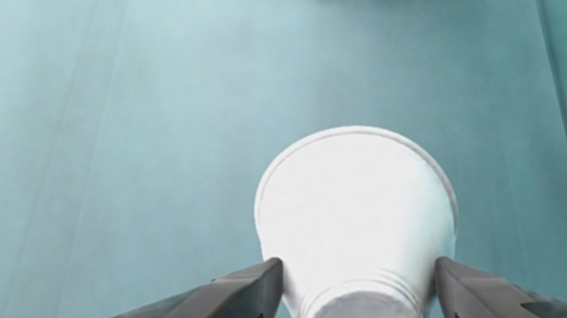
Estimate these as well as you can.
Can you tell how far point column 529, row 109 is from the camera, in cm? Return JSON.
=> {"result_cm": 38.2}
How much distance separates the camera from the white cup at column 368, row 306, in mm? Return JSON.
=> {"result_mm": 139}
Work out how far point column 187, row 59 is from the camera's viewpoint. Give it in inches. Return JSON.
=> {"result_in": 17.7}
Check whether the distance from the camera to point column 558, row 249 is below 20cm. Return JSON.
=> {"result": false}
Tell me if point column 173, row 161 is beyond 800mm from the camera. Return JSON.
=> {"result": false}
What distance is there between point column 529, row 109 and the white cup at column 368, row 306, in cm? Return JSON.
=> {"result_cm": 30.0}
